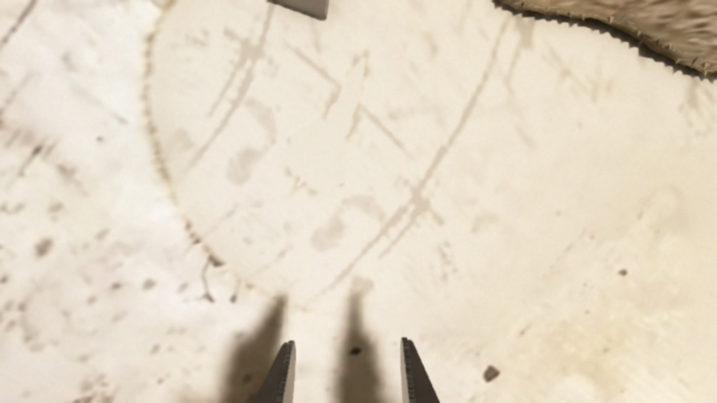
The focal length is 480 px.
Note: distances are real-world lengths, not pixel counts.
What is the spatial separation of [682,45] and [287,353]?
0.152 meters

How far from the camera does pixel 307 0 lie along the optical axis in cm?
15.4

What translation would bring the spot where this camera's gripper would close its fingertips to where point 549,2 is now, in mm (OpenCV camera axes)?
(62, -93, 50)

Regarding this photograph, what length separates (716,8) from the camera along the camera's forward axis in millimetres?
140

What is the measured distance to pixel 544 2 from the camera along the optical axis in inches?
5.94

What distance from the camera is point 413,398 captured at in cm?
8.4

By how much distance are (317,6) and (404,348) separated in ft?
0.366

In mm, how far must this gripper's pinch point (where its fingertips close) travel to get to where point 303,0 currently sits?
109

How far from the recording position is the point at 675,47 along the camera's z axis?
0.505 feet

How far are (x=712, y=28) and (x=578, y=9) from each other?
0.126ft

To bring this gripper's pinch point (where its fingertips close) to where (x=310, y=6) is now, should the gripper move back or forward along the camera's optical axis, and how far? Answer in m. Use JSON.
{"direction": "forward", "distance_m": 0.053}

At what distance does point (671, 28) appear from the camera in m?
0.149

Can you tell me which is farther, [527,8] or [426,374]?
[527,8]

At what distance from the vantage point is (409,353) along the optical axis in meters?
0.094

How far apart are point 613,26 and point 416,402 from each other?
0.463ft

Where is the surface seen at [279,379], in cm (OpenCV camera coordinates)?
(-1.5, 3.3, 8.9)

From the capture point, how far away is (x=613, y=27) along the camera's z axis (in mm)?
160

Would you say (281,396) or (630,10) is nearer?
(281,396)

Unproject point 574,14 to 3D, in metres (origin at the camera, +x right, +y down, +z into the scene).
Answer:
(0.070, -0.061, 0.156)

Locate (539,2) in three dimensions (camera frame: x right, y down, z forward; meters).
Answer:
(0.057, -0.063, 0.152)

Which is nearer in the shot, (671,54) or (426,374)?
(426,374)

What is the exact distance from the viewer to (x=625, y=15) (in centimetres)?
15.0

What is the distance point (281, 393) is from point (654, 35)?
155mm
